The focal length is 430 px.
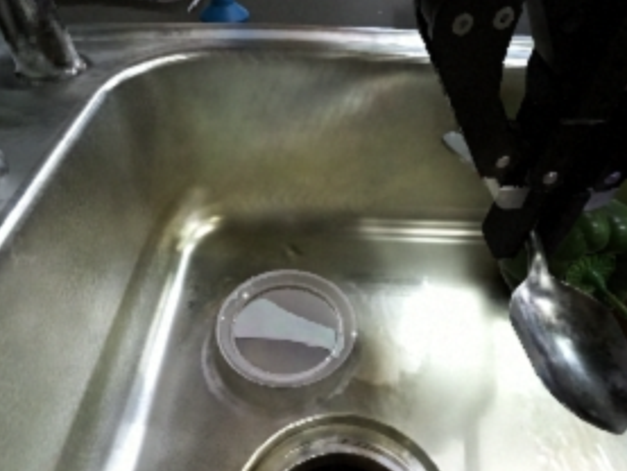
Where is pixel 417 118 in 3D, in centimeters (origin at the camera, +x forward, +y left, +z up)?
(29.4, -7.0, 7.6)

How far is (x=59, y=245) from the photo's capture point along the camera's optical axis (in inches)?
7.47

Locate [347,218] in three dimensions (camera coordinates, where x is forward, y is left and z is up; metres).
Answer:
(0.342, -0.027, 0.012)

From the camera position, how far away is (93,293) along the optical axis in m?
0.215

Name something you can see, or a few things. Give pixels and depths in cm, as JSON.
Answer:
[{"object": "round lid", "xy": [256, 363], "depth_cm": 25.8}, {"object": "small water tap", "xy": [41, 32], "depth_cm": 22.6}, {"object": "spoon", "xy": [553, 336], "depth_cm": 15.5}]

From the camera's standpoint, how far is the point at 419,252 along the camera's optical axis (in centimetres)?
32.9

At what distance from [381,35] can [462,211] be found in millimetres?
144

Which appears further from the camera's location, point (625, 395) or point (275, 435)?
point (275, 435)

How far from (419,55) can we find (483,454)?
0.235 meters

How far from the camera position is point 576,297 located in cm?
16.1

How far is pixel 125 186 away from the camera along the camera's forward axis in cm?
25.4

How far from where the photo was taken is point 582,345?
151mm

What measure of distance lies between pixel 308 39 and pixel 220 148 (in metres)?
0.092

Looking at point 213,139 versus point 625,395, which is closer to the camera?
point 625,395

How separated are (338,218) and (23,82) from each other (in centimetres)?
21.4

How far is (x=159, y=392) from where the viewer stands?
0.800 ft

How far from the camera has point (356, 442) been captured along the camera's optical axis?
23.5cm

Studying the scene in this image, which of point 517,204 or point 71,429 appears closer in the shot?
point 517,204
